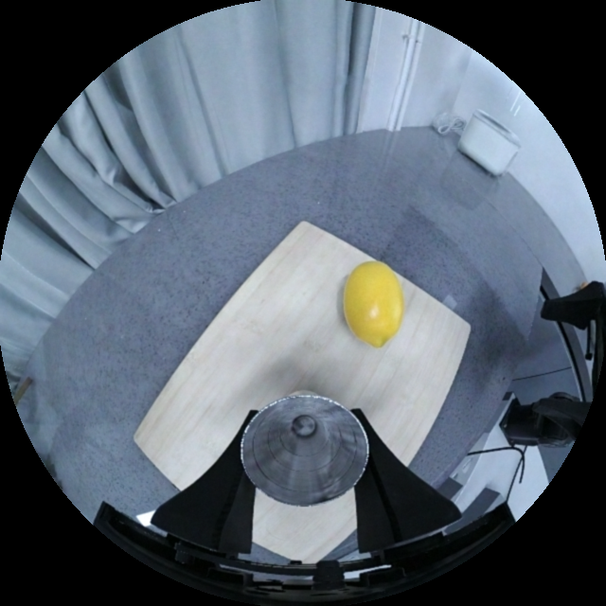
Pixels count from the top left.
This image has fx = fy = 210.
Relative to the camera, the silver metal jigger located at (312, 449) sits at a depth of 0.095m.
Between the white kitchen appliance located at (484, 150) and the yellow lemon located at (363, 314), the lens is nearest to the yellow lemon.
The distance between the lens and the point at (243, 297) is 0.234m.
Comparing the point at (156, 224) with the point at (459, 318), the nearer to the camera is the point at (459, 318).
